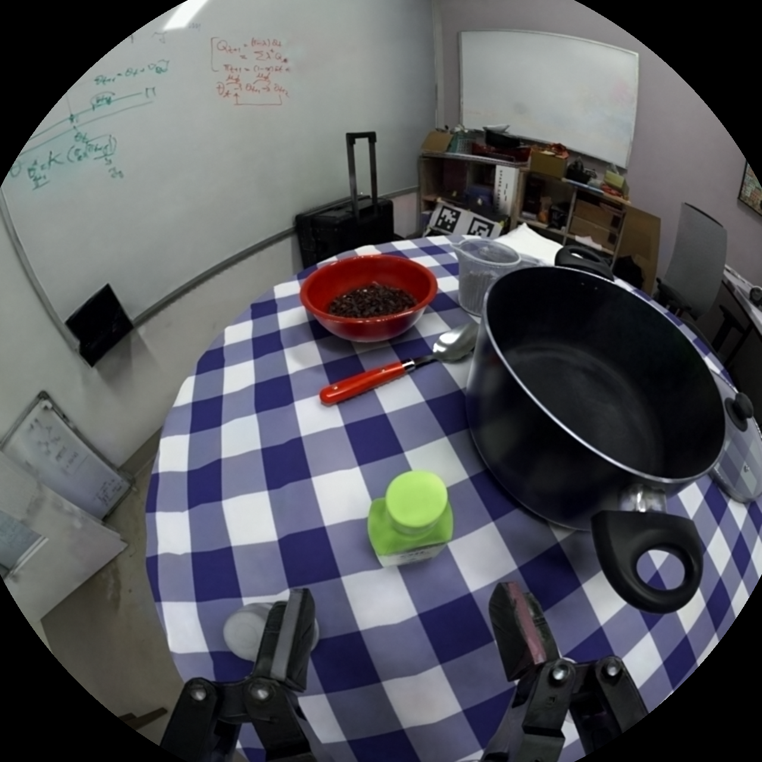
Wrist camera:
distance, fingertips to the red bowl located at (415, 281):
0.350 m.
jaw tips to the green oil bottle located at (414, 522) forward along the gripper's axis:
0.010 m.
gripper tip distance to the black pot located at (538, 393):
0.248 m.
finger alignment to the red-handled spoon located at (451, 350):
Right: 0.071 m, then up: 0.036 m.
